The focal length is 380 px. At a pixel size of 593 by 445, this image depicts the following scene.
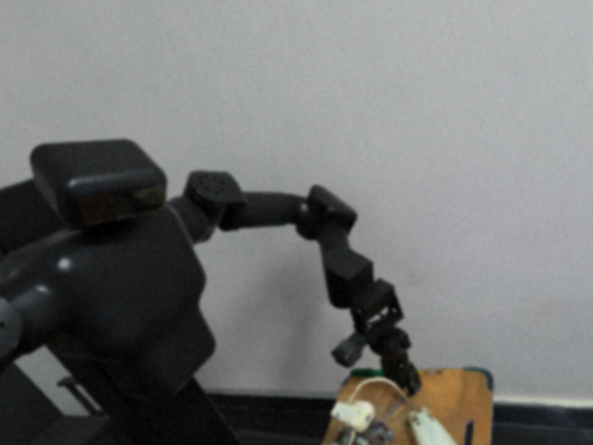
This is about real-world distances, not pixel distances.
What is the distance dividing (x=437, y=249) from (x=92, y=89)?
1231 millimetres

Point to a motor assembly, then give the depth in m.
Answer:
(367,432), 0.678 m

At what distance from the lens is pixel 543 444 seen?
1001mm

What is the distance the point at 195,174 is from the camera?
0.819 meters

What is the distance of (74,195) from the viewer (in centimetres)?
53.4

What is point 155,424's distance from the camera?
77.2 centimetres

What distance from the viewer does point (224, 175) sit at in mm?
858

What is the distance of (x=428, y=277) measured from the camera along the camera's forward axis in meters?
1.107

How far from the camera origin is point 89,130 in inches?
61.51

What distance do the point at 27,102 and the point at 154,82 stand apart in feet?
2.106

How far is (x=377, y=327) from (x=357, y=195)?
0.469m

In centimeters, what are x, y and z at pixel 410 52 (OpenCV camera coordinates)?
(27.3, -34.8, 93.7)

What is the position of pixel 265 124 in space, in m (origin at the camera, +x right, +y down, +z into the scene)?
(-0.065, -0.240, 1.191)

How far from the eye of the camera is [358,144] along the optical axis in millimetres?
1072
